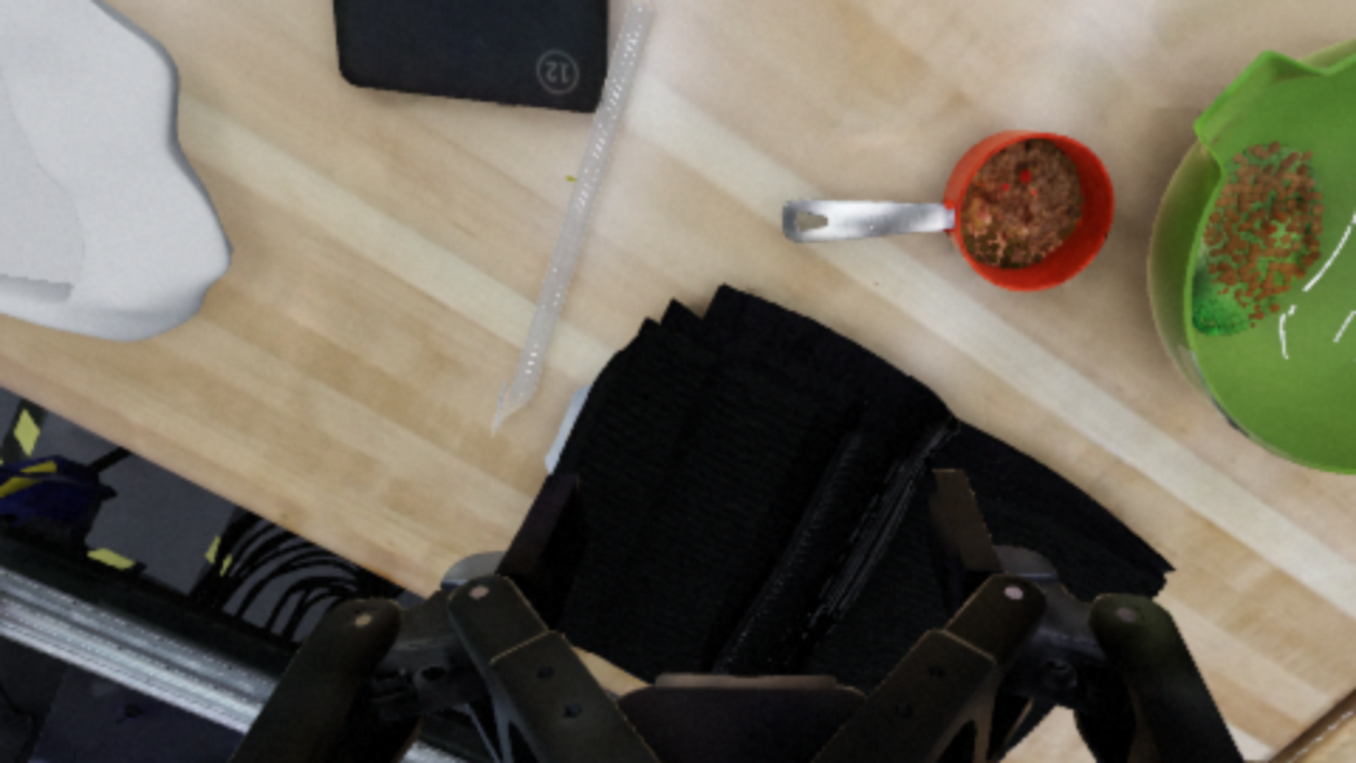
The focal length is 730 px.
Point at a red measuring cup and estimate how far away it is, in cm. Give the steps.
Pixel: (860, 224)
Edge pixels: (782, 210), (1113, 210)
Span in pixels = 1113 - 782 = 331 px
Real span ≈ 15.5 cm
Distance from the camera = focal length · real span / span in pixels = 730 · 15.5 / 331 = 34.2 cm
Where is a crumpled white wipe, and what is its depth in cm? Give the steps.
Pixel: (72, 185)
Edge pixels: (78, 332), (119, 11)
Span in pixels = √((119 - 78)² + (332 - 11)²) = 324 px
Real span ≈ 15.4 cm
Distance from the camera = focal length · real span / span in pixels = 730 · 15.4 / 324 = 34.7 cm
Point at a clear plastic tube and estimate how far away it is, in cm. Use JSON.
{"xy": [580, 213], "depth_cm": 35.4}
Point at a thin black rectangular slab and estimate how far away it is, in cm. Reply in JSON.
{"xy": [524, 29], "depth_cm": 32.8}
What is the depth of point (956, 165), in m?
0.360
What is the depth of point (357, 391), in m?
0.401
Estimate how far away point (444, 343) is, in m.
0.392
